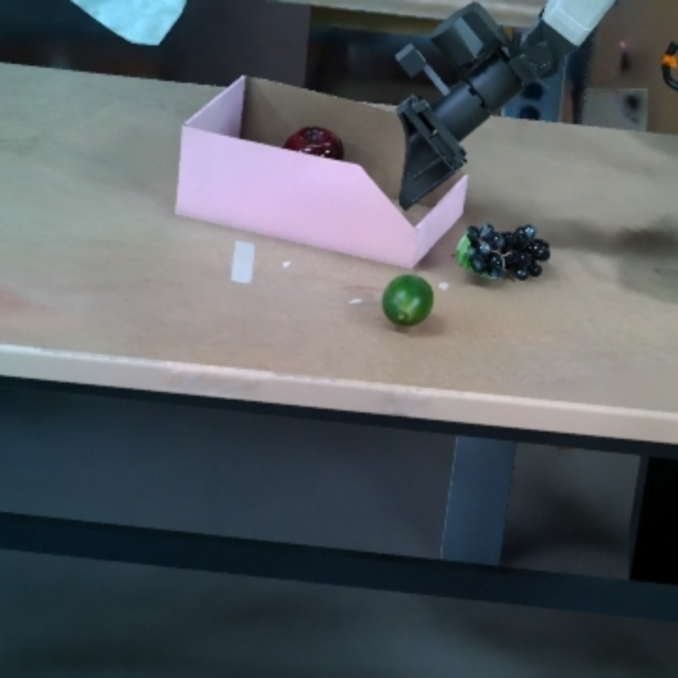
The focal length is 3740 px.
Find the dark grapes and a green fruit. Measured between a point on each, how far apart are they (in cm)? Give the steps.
Dark grapes: at (515, 255), depth ~ 446.7 cm
Green fruit: at (405, 307), depth ~ 428.0 cm
Gap in the image plane ~ 14.7 cm
Depth gap = 446.7 - 428.0 = 18.7 cm
Distance = sqrt(gap in the image plane**2 + depth gap**2) = sqrt(14.7**2 + 18.7**2) = 23.8 cm
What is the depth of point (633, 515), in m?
5.501
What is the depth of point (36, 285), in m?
4.310
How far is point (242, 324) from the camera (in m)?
4.274
